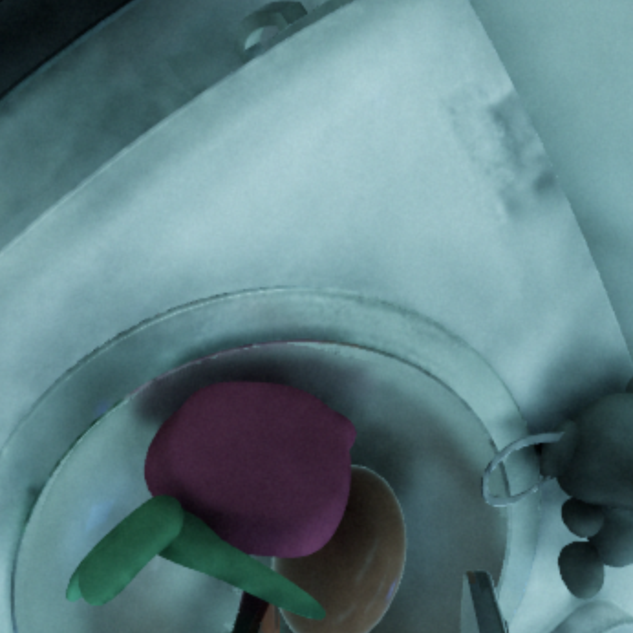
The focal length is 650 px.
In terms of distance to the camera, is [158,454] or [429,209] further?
[158,454]

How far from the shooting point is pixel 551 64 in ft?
0.455

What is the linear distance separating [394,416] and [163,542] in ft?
0.289

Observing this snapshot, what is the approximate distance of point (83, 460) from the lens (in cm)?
17.0

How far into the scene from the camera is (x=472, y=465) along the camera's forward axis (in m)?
0.186

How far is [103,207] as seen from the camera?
0.123 m

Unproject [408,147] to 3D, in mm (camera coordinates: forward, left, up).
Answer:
(143, -20, 39)

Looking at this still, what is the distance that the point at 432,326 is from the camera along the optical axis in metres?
0.153

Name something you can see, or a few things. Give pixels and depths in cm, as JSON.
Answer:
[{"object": "magenta toy", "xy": [240, 460], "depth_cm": 16.2}, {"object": "grey toy animal", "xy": [626, 491], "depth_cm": 15.4}]

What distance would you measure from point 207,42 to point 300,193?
1.530ft

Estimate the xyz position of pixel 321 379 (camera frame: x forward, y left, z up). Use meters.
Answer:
(0.195, -0.001, -0.019)

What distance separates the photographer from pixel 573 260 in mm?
166

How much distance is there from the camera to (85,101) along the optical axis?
1.686 feet

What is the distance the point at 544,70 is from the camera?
14.2 centimetres

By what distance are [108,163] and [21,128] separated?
0.451m

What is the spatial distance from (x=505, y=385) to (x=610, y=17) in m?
0.096

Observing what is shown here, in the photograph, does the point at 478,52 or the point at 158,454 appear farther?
the point at 158,454
